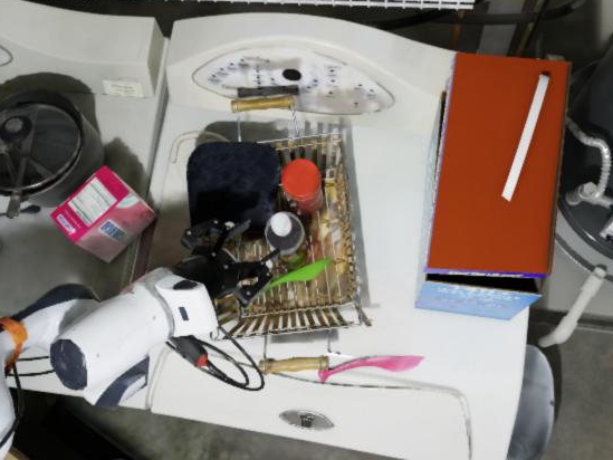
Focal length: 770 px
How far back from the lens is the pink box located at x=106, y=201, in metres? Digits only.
1.22
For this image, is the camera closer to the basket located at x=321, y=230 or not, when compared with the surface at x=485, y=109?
no
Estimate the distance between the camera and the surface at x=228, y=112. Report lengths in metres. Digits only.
1.40
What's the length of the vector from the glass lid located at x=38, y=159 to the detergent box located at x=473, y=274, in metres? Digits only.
0.71
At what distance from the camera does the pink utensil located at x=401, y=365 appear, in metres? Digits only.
1.28
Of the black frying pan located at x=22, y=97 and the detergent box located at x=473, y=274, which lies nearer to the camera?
detergent box
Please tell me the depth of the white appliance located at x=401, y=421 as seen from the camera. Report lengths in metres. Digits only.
1.30
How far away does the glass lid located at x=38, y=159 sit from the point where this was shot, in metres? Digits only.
1.23
